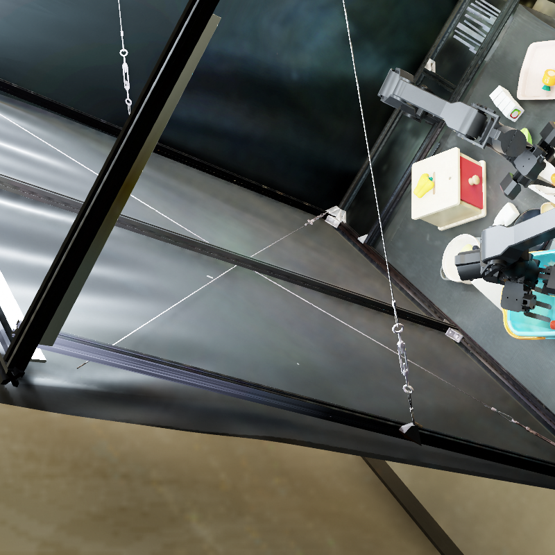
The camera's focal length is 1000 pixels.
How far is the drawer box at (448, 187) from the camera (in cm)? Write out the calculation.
Physical size: about 20.2 cm
Edges: (448, 149), (448, 228)
Apparent size = 228 - 149 = 79 px
Distance from the camera = focal length * physical size / apparent size = 1000 * 20.2 / 79 = 255.7 cm
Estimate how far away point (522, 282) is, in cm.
194.8
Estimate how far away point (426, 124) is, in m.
2.674
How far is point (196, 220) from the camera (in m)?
2.088
